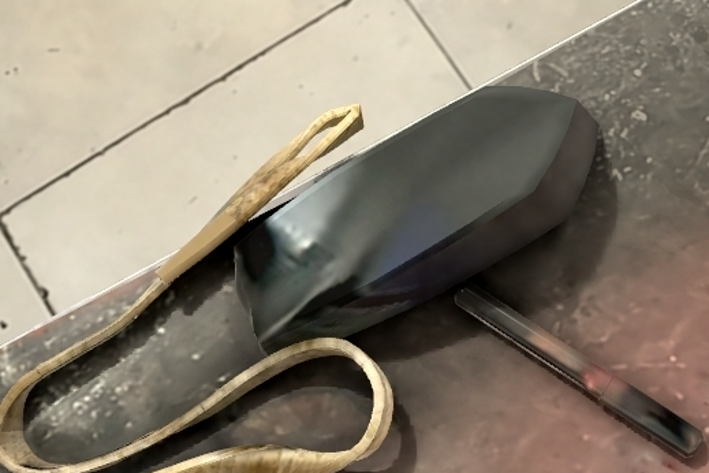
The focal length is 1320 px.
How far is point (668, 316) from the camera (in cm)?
62.8
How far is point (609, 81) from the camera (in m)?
0.659
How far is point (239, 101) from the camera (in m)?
1.783
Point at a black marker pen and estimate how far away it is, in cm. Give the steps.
Pixel: (517, 326)
Endpoints: (459, 289), (699, 448)
Size in pixels = √((699 − 459)² + (448 − 289)²) = 288 px
True size ≈ 13.1 cm
Depth = focal length × true size / size in pixels = 1320 × 13.1 / 288 = 60.0 cm
